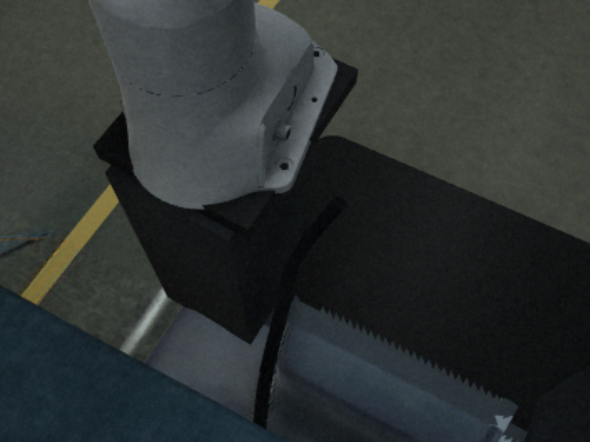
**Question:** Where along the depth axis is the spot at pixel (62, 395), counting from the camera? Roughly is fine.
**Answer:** 20 inches

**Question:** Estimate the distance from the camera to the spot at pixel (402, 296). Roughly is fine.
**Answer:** 45 inches

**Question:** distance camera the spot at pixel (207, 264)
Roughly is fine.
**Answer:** 26 inches

